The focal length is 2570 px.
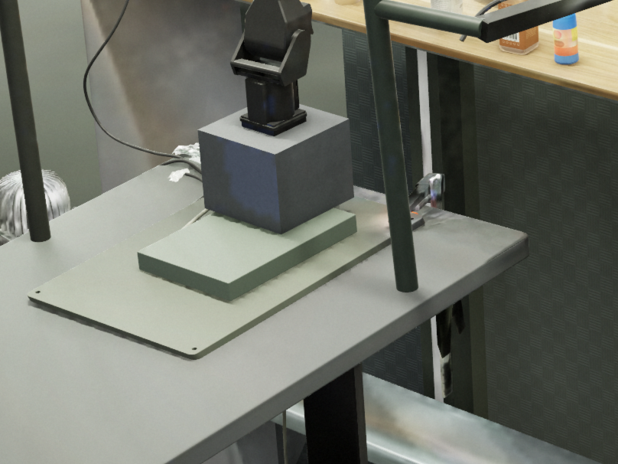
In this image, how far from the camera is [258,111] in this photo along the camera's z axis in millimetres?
3307

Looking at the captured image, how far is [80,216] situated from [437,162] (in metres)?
0.985

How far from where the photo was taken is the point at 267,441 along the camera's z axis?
4498mm

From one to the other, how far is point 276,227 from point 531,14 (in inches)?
19.55

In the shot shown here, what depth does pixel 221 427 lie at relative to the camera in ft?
9.648

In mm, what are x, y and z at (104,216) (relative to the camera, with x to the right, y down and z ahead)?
(-279, -21, 3496)

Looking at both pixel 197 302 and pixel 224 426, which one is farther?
pixel 197 302

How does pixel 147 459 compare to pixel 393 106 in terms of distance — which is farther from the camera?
pixel 393 106

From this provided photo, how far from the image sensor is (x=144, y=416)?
9.770 ft

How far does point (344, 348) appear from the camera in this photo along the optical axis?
3.088 meters

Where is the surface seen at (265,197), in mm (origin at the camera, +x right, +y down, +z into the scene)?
(-57, -45, 3298)

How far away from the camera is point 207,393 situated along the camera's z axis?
301.7 cm

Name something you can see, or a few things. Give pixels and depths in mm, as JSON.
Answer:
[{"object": "blue bottle", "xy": [567, 57], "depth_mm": 3450}]

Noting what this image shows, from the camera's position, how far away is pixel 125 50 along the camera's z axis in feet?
13.564

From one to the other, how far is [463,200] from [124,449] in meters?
1.580

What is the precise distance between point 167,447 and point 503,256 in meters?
0.600

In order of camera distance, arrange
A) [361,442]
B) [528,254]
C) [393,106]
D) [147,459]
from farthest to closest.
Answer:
[361,442], [528,254], [393,106], [147,459]

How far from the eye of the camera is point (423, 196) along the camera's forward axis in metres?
3.414
